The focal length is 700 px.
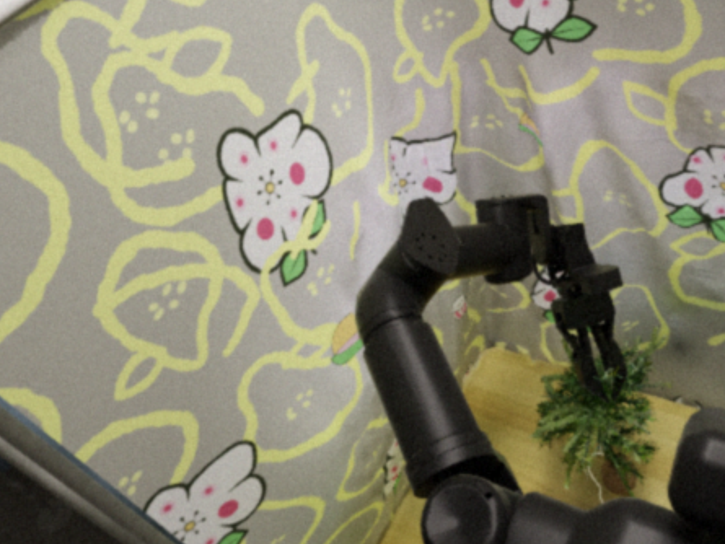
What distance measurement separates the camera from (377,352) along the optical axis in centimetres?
74.6

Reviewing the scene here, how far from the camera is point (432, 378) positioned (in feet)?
2.33

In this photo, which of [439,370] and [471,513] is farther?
[439,370]

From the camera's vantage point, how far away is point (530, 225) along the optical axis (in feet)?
3.50

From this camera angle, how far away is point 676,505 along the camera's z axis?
49.7cm

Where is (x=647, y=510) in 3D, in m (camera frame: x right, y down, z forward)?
(0.243, 0.203, 0.571)

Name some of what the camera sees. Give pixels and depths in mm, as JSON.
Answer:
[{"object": "small green artificial tree", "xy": [588, 417], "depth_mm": 1076}]

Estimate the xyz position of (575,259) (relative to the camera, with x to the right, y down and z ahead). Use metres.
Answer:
(0.311, -0.018, 0.988)

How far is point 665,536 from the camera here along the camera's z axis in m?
0.55

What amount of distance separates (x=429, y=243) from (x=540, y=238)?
290 millimetres

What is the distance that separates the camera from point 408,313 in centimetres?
76.8

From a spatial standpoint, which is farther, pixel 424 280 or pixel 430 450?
pixel 424 280

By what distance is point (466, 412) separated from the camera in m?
0.70

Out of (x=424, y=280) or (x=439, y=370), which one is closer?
(x=439, y=370)

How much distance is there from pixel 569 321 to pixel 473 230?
0.21 m

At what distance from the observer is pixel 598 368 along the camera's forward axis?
43.46 inches

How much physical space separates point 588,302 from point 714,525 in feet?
1.84

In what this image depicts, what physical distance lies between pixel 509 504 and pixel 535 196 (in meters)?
0.51
